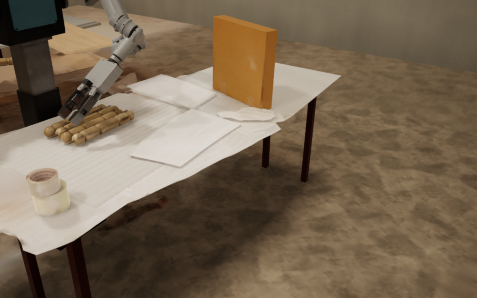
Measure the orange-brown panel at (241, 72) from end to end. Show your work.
True size: about 38.6 cm
Edge pixels: (239, 101), (245, 21)
Size in pixels = sqrt((245 - 239)^2 + (101 - 21)^2) = 80 px
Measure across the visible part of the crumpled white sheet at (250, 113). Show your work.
True size: about 26.3 cm
Edge pixels: (216, 113), (273, 113)
Size in pixels = 273 - 216 = 57 px
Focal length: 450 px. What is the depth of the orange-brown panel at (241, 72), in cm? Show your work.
Distance = focal length * true size / size in pixels = 450 * 38.6 / 80 = 217.1 cm
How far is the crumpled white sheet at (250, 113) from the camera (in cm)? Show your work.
Distance = focal length * true size / size in pixels = 450 * 26.3 / 57 = 207.6 cm
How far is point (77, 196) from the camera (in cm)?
149.0
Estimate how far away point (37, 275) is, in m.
1.917
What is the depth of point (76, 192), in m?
1.512
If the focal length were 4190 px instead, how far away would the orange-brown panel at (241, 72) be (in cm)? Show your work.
Distance = focal length * true size / size in pixels = 4190 * 38.6 / 80 = 2021.7 cm
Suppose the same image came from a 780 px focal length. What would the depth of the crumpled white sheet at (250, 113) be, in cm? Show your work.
Distance = focal length * true size / size in pixels = 780 * 26.3 / 57 = 359.9 cm
